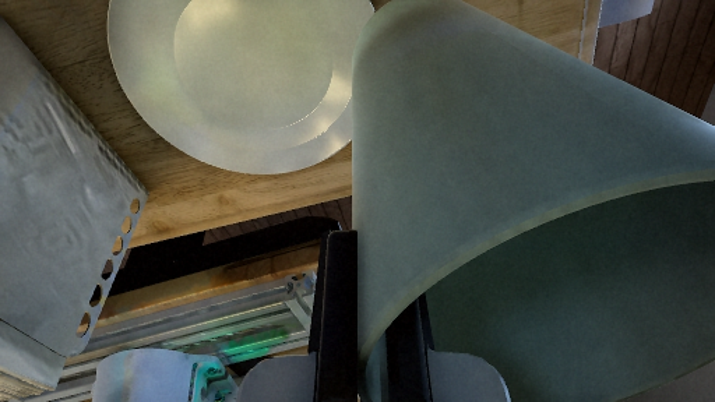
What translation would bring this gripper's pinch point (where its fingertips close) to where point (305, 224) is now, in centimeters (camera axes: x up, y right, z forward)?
(-2.0, -7.7, 49.7)

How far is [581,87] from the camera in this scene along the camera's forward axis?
7.1cm

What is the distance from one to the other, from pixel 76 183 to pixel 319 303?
0.27m

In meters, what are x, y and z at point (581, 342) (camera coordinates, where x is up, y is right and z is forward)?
(-0.039, 0.062, 0.114)

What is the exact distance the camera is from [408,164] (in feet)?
0.25

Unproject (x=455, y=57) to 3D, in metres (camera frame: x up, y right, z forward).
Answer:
(0.032, 0.022, 0.093)

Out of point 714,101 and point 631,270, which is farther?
point 714,101

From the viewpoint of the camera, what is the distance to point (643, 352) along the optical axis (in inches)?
4.12

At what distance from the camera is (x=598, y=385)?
0.11 meters

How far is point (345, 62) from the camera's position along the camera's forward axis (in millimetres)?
282

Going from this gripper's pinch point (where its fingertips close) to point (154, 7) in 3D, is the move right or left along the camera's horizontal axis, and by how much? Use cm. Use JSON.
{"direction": "left", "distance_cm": 12.3}

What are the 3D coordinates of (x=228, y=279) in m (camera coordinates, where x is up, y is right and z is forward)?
(-0.102, -0.167, 0.535)

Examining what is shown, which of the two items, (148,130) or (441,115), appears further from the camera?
(148,130)

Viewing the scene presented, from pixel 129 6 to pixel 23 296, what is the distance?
0.17 m

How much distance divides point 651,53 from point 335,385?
1.57 m

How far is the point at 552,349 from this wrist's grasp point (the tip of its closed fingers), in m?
0.06

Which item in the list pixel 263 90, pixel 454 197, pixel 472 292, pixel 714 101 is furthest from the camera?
pixel 714 101

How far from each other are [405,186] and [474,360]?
31 millimetres

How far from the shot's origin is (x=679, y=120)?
61 mm

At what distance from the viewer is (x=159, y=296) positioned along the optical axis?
54.8cm

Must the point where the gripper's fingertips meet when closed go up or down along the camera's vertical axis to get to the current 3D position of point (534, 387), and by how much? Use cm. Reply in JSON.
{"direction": "down", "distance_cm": 3.8}

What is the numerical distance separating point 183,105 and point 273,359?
0.870 ft

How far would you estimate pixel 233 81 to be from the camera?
0.942ft

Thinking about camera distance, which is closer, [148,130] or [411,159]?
[411,159]

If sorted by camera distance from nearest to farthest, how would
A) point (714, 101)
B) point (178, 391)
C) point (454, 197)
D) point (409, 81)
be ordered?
point (454, 197) < point (409, 81) < point (178, 391) < point (714, 101)

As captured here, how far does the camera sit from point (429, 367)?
0.222 ft

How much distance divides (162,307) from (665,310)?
0.56 metres
